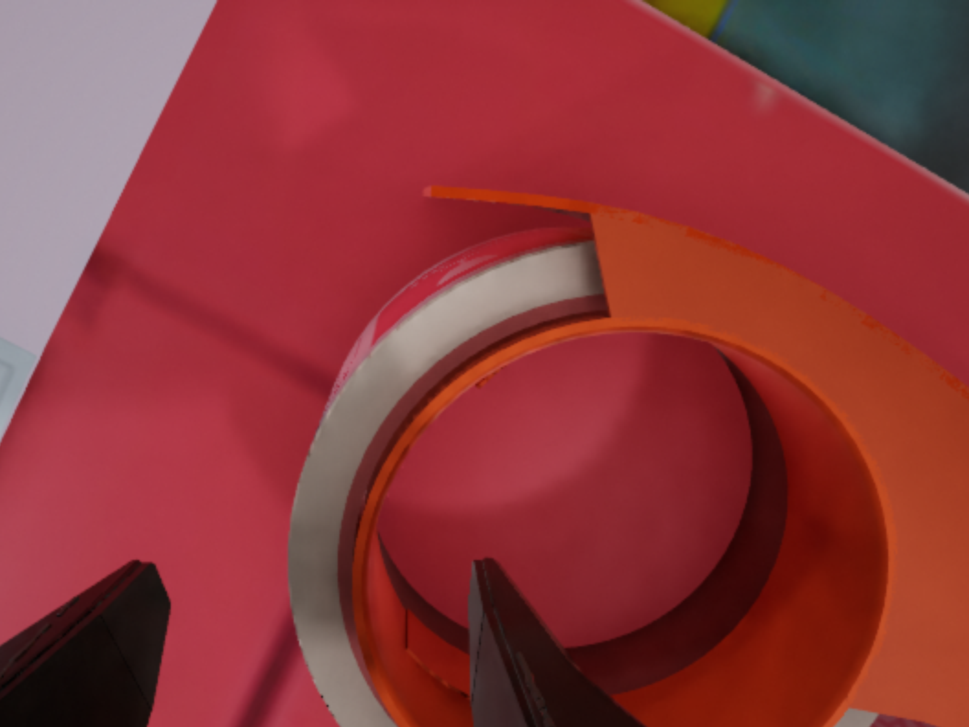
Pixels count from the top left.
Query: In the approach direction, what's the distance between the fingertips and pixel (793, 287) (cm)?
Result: About 2.7cm along the axis.
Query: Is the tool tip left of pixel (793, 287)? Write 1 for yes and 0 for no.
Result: 1
